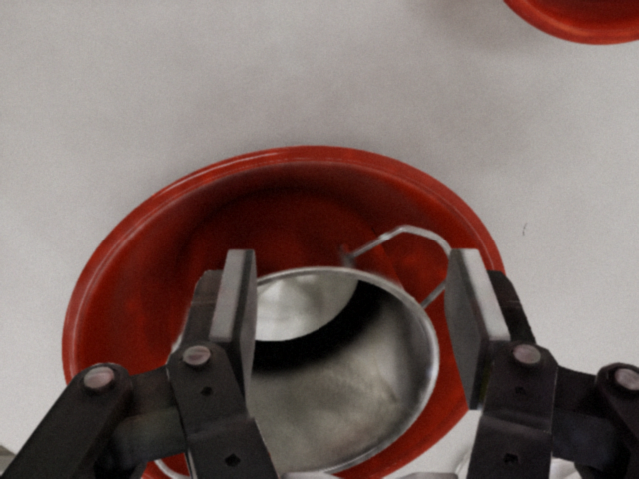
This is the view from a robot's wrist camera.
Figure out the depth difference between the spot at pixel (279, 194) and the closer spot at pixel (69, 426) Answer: by 0.134m
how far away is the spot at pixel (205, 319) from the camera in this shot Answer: About 0.153m.
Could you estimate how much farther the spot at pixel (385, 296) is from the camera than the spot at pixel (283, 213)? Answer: I'd say 0.044m.
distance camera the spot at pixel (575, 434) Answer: It's 0.132m away.
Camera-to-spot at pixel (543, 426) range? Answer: Maybe 0.120m.
